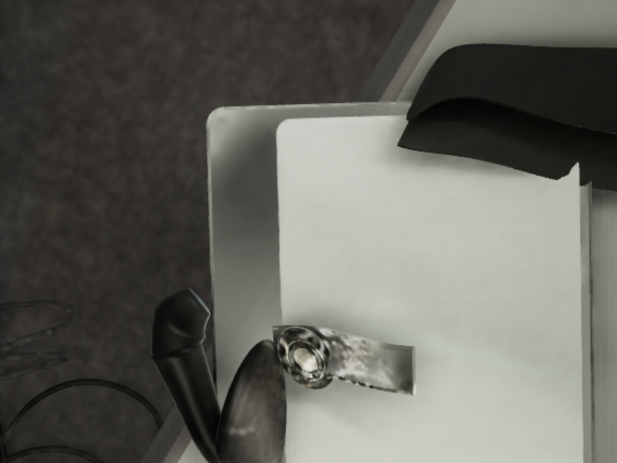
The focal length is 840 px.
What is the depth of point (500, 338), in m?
0.151
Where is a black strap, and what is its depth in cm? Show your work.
Location: (575, 98)
Edge pixels: (509, 167), (513, 45)
Apparent size = √((513 − 509)² + (167 − 45)²) = 122 px
Actual size ≈ 2.1 cm
Depth = focal length × actual size ÷ apparent size = 840 × 2.1 ÷ 122 = 14.5 cm
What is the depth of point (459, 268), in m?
0.151
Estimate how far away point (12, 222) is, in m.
0.907
